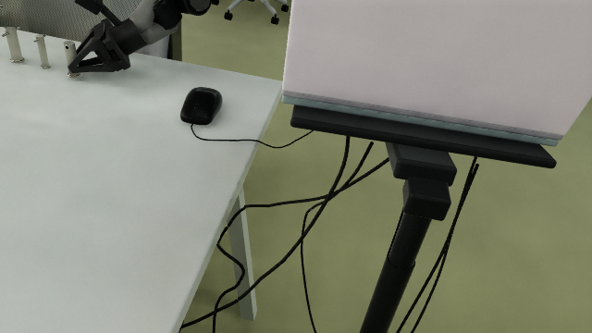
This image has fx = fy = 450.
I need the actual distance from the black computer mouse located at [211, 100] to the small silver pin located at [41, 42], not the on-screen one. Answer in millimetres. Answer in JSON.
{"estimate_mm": 347}
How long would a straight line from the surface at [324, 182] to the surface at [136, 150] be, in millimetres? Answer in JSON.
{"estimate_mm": 1285}
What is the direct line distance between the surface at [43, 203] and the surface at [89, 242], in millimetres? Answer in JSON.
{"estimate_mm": 97}
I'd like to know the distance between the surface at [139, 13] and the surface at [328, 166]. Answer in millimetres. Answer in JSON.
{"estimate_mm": 1314}
